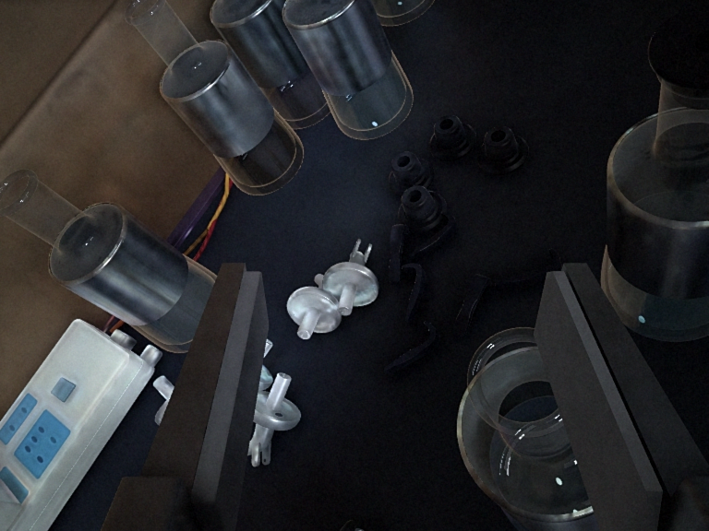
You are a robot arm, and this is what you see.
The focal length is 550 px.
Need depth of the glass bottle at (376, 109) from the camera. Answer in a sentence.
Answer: The photo places the glass bottle at (376, 109) at a depth of 15.5 in.
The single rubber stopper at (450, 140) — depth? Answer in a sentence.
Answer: Along the camera's viewing axis, the single rubber stopper at (450, 140) is 14.6 in out.
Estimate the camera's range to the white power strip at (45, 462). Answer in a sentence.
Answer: As far as I can tell, the white power strip at (45, 462) is 13.5 in from the camera.
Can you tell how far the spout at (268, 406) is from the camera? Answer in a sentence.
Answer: The camera is separated from the spout at (268, 406) by 12.4 in.
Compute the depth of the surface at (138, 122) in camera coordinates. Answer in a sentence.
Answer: The distance between the lens and the surface at (138, 122) is 15.7 in.
